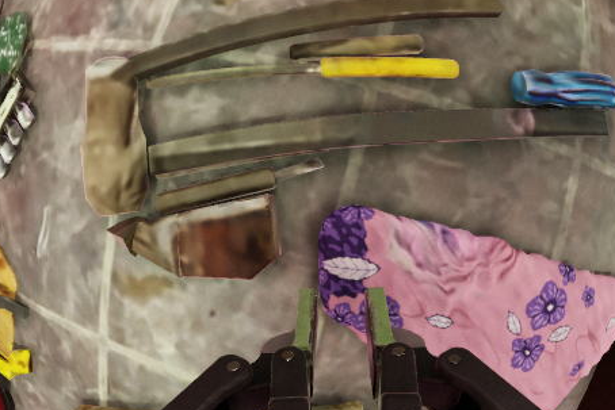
**need width of the rusty block
(in inches)**
Approx. 1.4 inches.

**Which has the lower depth value, the blue streaked cylinder @ (530, 87) or the green circuit board @ (11, 54)?**
The blue streaked cylinder.

